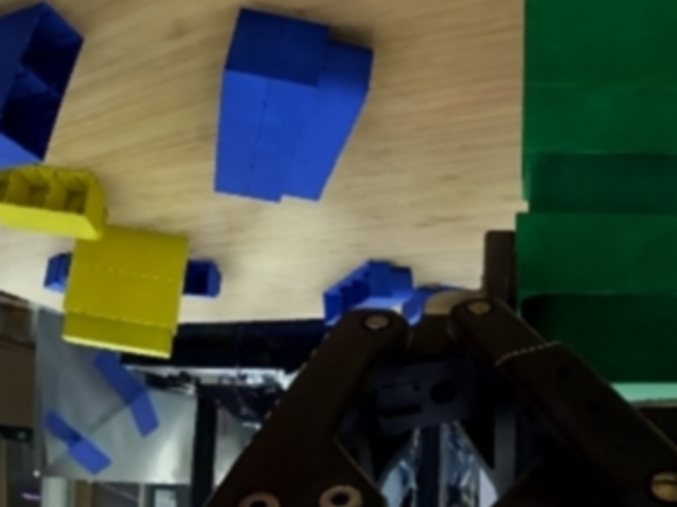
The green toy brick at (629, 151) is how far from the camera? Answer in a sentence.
Relative to the camera, the green toy brick at (629, 151) sits at a depth of 6 inches.
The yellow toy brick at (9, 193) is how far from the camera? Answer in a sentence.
Relative to the camera, the yellow toy brick at (9, 193) sits at a depth of 17 inches.
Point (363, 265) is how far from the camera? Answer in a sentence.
Relative to the camera, point (363, 265) sits at a depth of 22 inches.
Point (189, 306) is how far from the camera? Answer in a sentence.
Relative to the camera, point (189, 306) sits at a depth of 32 inches.
